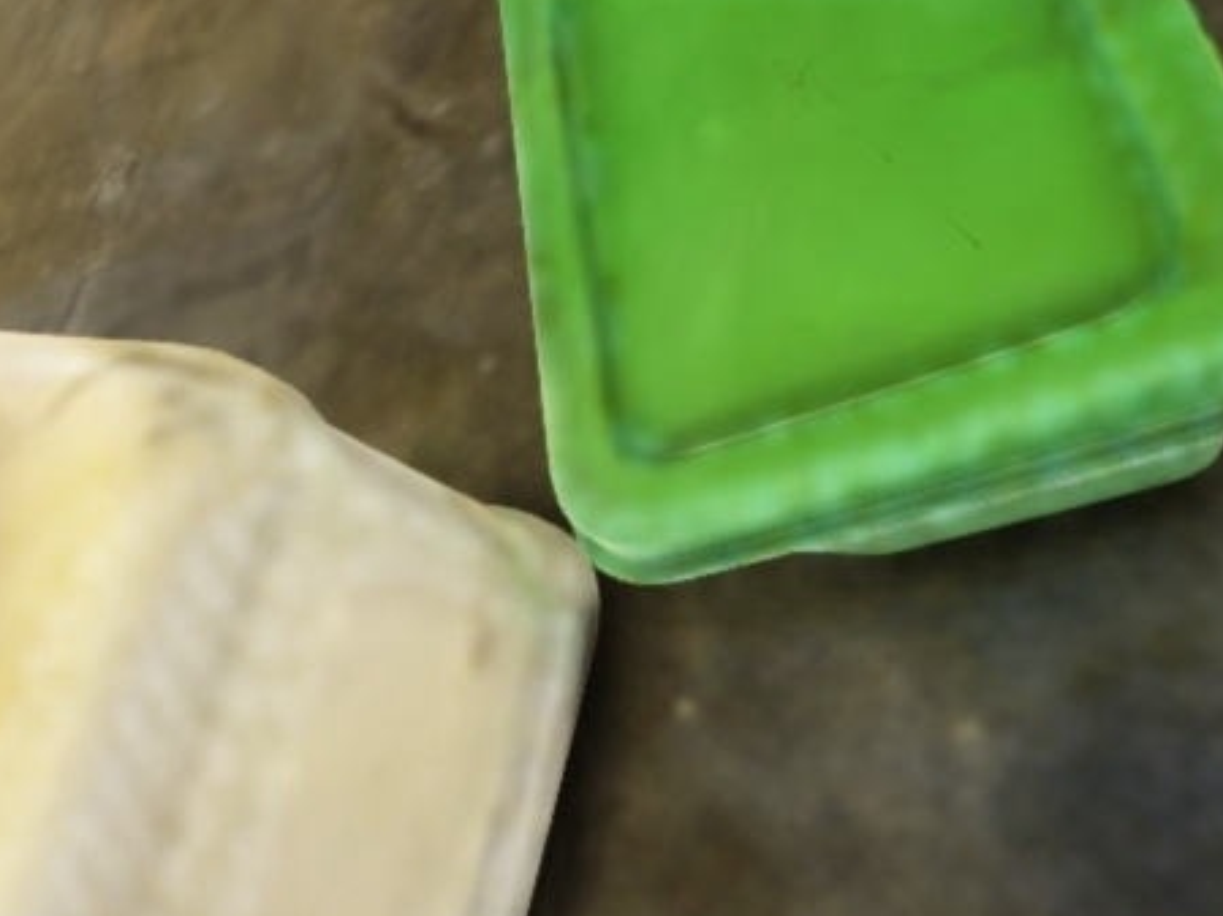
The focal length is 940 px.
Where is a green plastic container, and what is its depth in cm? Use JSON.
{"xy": [778, 210], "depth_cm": 11.3}
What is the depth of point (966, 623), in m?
0.147
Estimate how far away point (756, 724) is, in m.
0.155
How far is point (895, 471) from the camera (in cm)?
9.5
